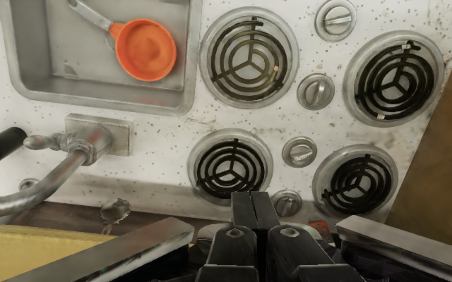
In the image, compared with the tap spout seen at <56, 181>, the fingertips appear lower.
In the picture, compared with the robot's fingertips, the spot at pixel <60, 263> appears lower.
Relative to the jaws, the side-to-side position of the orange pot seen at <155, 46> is 11.9 centimeters left.
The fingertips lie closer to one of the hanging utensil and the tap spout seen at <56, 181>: the tap spout.
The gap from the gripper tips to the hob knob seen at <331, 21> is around 32.1 centimeters.
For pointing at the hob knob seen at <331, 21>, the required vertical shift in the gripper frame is up.
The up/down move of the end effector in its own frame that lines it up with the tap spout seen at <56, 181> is 3.8 centimeters down.
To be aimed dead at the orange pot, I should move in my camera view up.
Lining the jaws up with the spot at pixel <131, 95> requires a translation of 15.2 centimeters left and 5.0 centimeters up.
